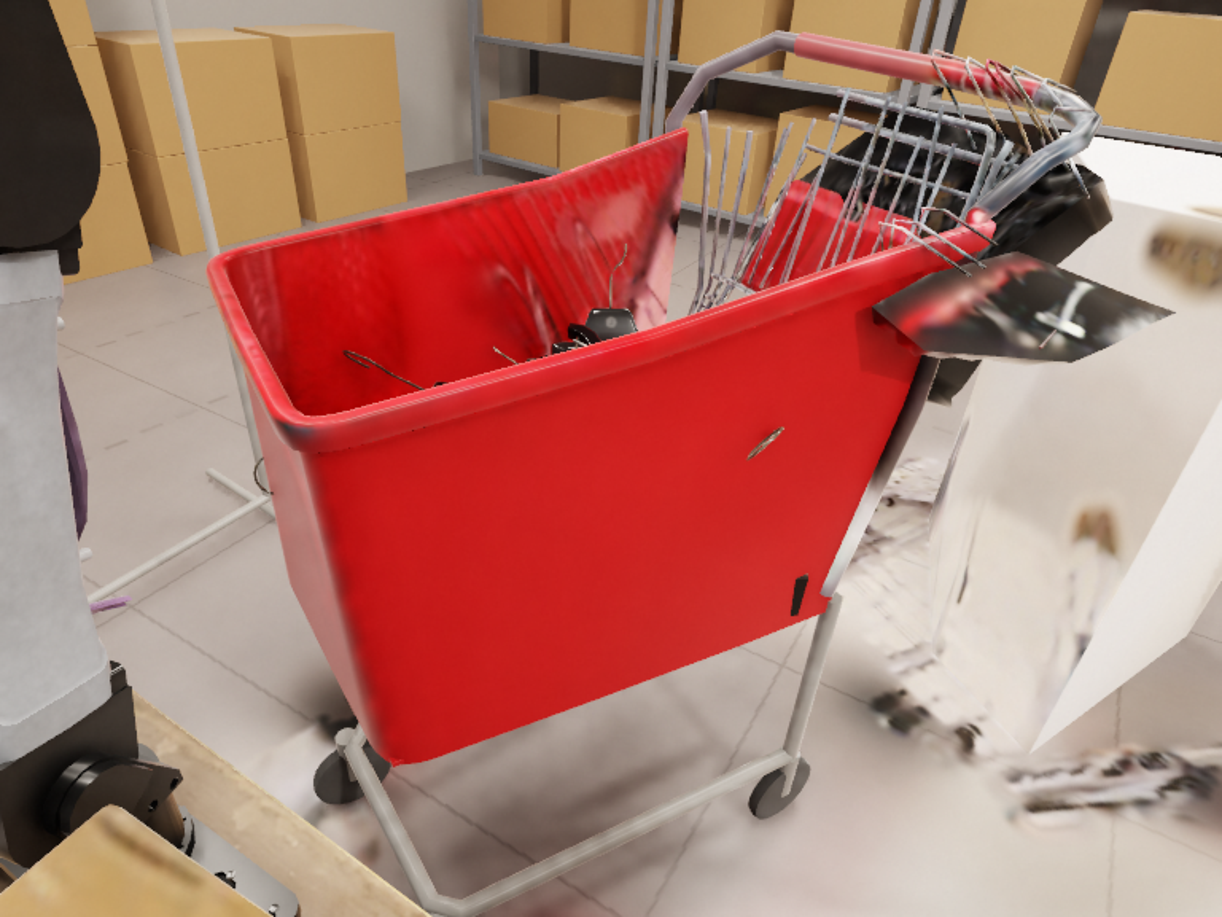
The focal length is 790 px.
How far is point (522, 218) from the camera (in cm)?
101.7
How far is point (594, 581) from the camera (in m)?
0.798
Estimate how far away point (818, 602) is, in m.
1.039
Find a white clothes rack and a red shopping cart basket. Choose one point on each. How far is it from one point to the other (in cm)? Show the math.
White clothes rack: at (198, 183), depth ≈ 146.3 cm
Red shopping cart basket: at (642, 553), depth ≈ 81.2 cm
Gap across the image ≈ 100.4 cm
Depth gap = 146.3 - 81.2 = 65.1 cm
Straight-line distance = sqrt(gap across the image^2 + depth gap^2) = sqrt(100.4^2 + 65.1^2) = 119.7 cm
